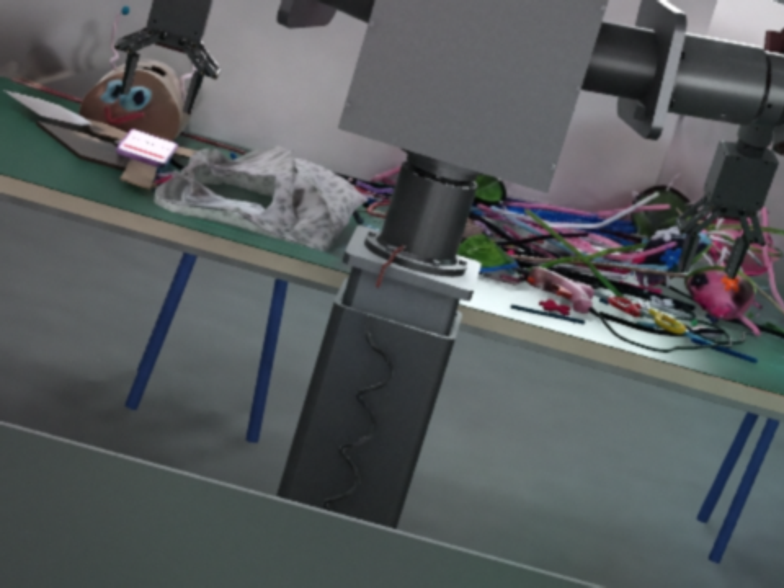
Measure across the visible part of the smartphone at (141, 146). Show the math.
True span ≈ 7.6 cm
Endpoints: (122, 140), (171, 157)
Span in pixels = sqrt((171 - 122)^2 + (157 - 140)^2) = 52 px
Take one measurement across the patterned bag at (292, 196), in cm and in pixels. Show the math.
True span ≈ 25.3 cm
Endpoints: (184, 168), (352, 212)
Span in pixels = sqrt((352 - 184)^2 + (212 - 168)^2) = 174 px
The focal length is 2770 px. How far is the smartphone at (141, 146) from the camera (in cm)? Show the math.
Distance from the camera = focal length * true span / span in pixels = 2770 * 7.6 / 52 = 404.8 cm
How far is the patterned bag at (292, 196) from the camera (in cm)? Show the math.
Distance from the camera = focal length * true span / span in pixels = 2770 * 25.3 / 174 = 402.8 cm
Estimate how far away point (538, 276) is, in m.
4.098
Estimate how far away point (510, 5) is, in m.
3.388
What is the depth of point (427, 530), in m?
5.232
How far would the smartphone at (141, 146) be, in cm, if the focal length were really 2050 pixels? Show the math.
Distance from the camera = focal length * true span / span in pixels = 2050 * 7.6 / 52 = 299.6 cm
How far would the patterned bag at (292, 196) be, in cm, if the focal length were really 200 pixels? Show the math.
Distance from the camera = focal length * true span / span in pixels = 200 * 25.3 / 174 = 29.1 cm
